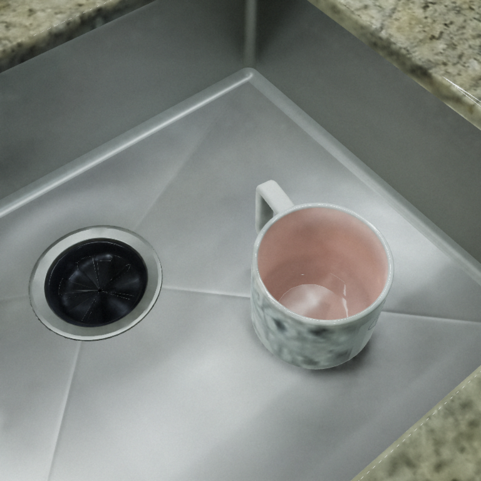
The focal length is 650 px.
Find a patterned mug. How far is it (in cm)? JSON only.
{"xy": [319, 262], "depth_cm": 55.1}
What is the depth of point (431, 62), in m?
0.482
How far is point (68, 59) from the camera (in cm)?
53.0
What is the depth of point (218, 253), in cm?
57.7
